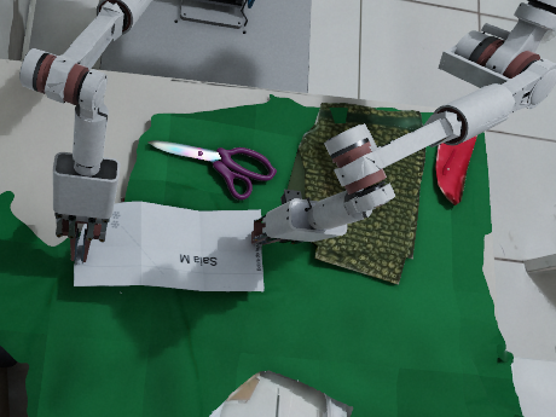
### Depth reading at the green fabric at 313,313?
41.8 inches

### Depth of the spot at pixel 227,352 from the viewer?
39.4 inches

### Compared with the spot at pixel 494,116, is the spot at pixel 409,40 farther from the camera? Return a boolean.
true

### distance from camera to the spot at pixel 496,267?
87.0 inches

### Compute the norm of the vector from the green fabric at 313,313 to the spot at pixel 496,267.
52.0 inches

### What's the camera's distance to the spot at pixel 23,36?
70.7 inches

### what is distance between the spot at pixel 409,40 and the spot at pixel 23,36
53.3 inches

